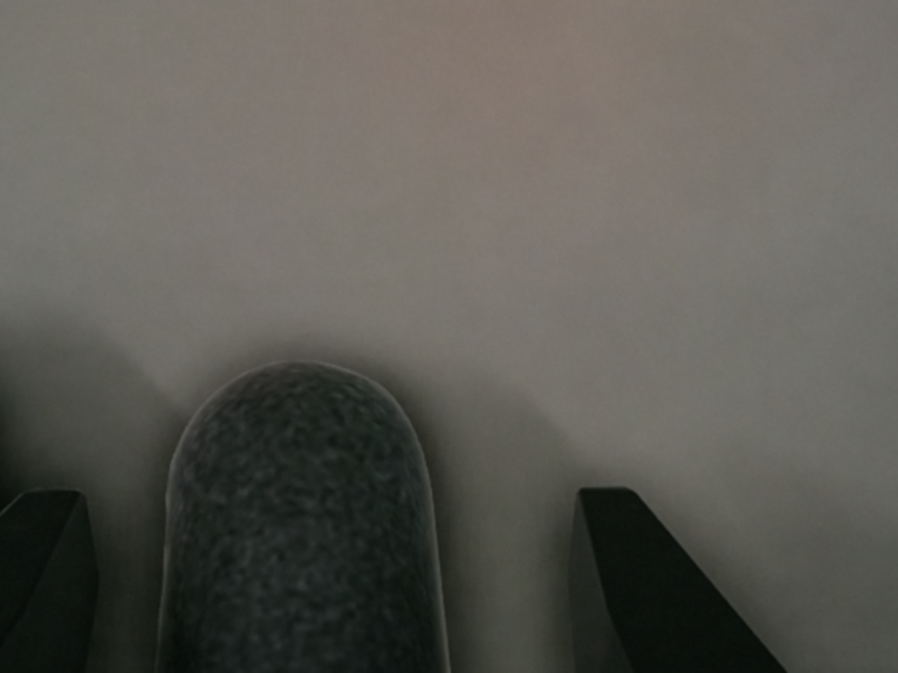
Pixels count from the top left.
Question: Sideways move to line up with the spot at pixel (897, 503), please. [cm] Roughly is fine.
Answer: right 5 cm

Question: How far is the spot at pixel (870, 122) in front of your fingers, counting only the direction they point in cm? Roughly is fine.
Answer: about 4 cm

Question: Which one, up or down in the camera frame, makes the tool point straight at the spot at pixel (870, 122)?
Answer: up

